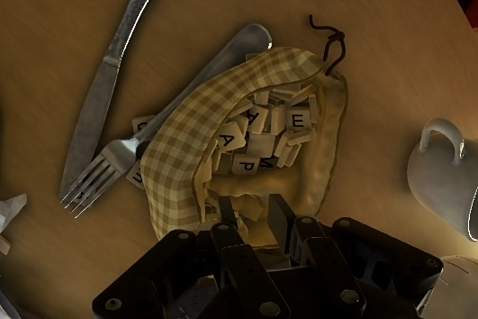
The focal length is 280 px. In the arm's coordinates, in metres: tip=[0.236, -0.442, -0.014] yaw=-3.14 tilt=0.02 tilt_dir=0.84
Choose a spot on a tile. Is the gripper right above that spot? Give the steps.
Tile: pixel (293, 113)
Where the gripper would land: (239, 187)
Error right in the image ~ 0.037 m
Error up in the image ~ 0.055 m
Image right, in the arm's axes = (cos(yaw), sin(yaw)) = (cos(-3.14), sin(-3.14)) = (-1.000, -0.002)
Image up, in the arm's axes = (-sin(yaw), cos(yaw)) = (0.002, -1.000)
Move = error right * image right + error up * image up = 0.037 * (-1.000, -0.002) + 0.055 * (0.002, -1.000) = (-0.037, -0.055) m
Goal = tip + move = (0.236, -0.442) + (-0.037, -0.055) = (0.199, -0.497) m
Length of the move = sqrt((-0.037)**2 + (-0.055)**2) = 0.066 m
Lined up (within 0.02 m)? 0.066 >= 0.02, so no
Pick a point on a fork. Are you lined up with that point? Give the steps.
Fork: pixel (229, 59)
Where the gripper would land: (239, 187)
Error right in the image ~ -0.006 m
Error up in the image ~ 0.095 m
Image right, in the arm's axes = (cos(yaw), sin(yaw)) = (cos(-3.14), sin(-3.14)) = (-1.000, -0.002)
Image up, in the arm's axes = (-sin(yaw), cos(yaw)) = (0.002, -1.000)
Move = error right * image right + error up * image up = -0.006 * (-1.000, -0.002) + 0.095 * (0.002, -1.000) = (0.006, -0.095) m
Goal = tip + move = (0.236, -0.442) + (0.006, -0.095) = (0.242, -0.537) m
Length of the move = sqrt(0.006**2 + (-0.095)**2) = 0.095 m
Lined up (within 0.02 m)? 0.095 >= 0.02, so no
